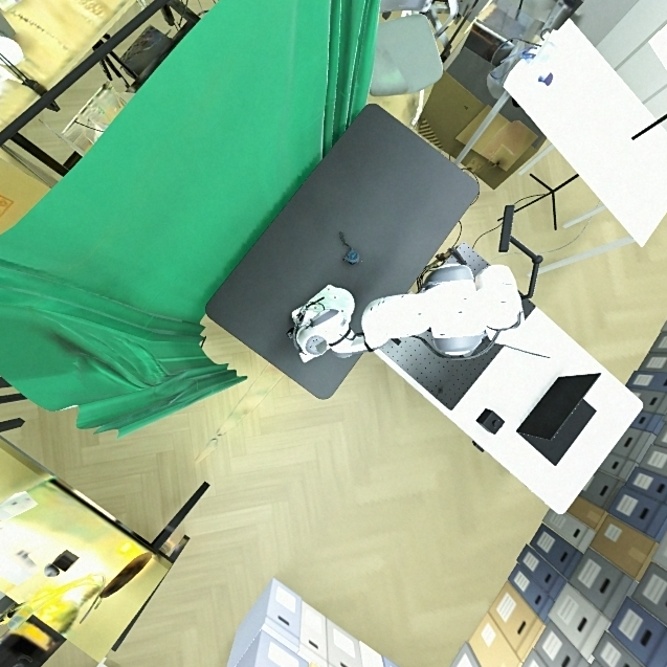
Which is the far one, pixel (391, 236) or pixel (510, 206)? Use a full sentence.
Comparing how far pixel (391, 236) and pixel (510, 206) are from the camera, the farther is pixel (391, 236).
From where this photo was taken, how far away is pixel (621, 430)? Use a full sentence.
The range from the camera to pixel (621, 430) is 1.26 metres.
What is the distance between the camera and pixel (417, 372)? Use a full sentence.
In camera coordinates, pixel (417, 372) has a depth of 1.19 metres.
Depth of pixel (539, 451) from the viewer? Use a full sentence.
From the lens, pixel (539, 451) is about 1.22 metres away.
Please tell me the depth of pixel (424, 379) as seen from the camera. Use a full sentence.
From the viewpoint of this photo, pixel (424, 379) is 1.19 metres away.
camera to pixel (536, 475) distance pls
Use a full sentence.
The distance between the lens and pixel (536, 475) is 1.22 metres.
